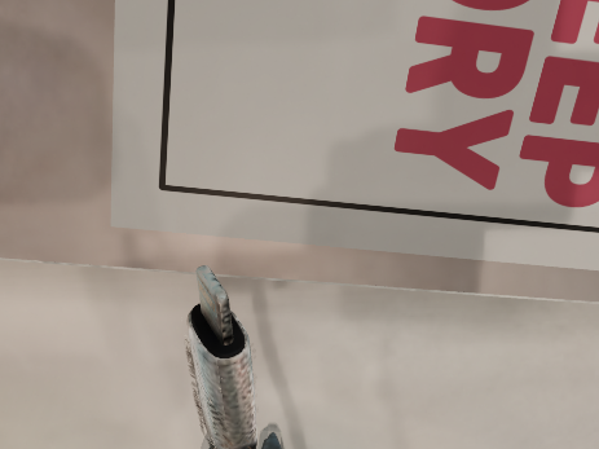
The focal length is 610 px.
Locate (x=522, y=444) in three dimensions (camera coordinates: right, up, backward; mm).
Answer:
(53, -51, -151)

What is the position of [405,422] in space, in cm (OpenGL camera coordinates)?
(2.5, -4.4, -14.6)

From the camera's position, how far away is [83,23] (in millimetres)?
81

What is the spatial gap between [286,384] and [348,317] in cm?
2.2

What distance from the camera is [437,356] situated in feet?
0.453

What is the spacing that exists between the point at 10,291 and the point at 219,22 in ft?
0.252

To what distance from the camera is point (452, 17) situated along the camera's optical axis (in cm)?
8.2

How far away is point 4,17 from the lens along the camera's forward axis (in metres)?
0.081

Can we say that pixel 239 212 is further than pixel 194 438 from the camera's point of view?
No

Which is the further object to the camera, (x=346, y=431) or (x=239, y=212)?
(x=346, y=431)

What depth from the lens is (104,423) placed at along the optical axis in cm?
14.4

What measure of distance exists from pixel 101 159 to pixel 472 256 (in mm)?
60

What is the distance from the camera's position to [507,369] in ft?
0.461

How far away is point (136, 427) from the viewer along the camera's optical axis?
0.474 feet

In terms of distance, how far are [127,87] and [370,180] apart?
3.8 cm

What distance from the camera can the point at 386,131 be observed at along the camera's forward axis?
3.54 inches
